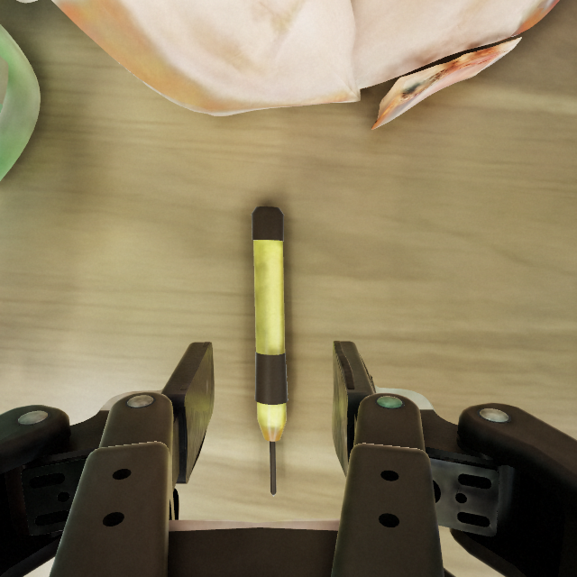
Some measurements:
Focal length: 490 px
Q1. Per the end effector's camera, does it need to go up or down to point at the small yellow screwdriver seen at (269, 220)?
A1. Up

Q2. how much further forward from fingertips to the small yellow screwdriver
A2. 6.1cm

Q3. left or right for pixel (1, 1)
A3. Left

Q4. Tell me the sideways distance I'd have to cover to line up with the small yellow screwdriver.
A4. 0.3cm left

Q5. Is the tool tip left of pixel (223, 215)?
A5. No

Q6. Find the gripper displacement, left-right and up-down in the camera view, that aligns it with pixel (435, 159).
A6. 6.6cm right, 6.3cm up

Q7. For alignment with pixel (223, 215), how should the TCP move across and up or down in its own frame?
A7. 2.3cm left, 4.0cm up

